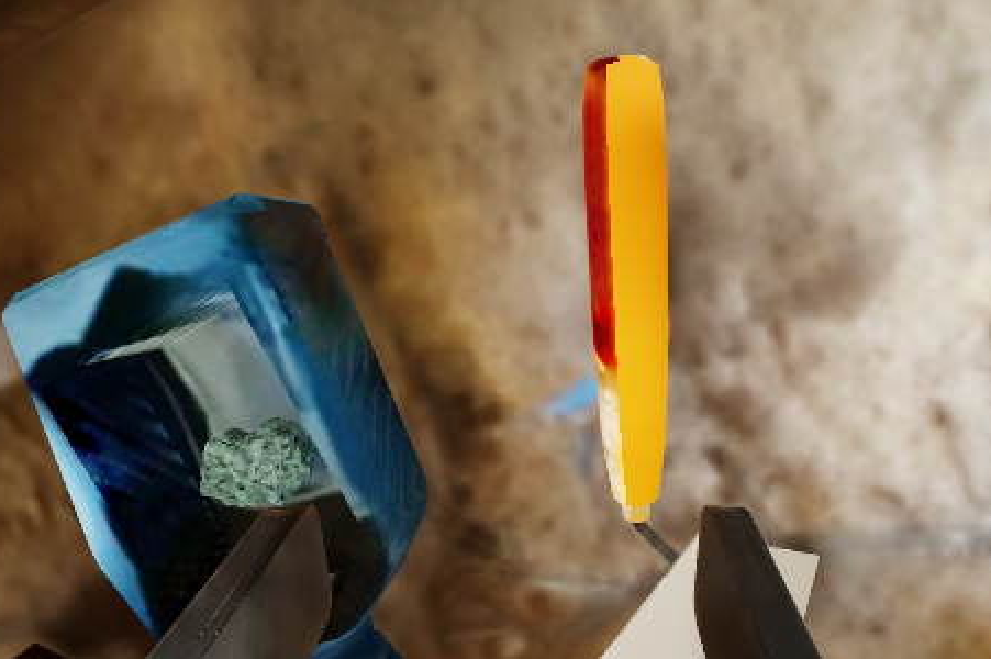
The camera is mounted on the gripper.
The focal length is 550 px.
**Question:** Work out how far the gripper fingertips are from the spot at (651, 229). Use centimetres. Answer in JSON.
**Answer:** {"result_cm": 11.9}

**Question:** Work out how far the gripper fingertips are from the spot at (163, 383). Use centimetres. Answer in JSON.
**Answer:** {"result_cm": 20.6}

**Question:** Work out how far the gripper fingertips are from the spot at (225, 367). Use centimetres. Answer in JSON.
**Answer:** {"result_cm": 18.5}

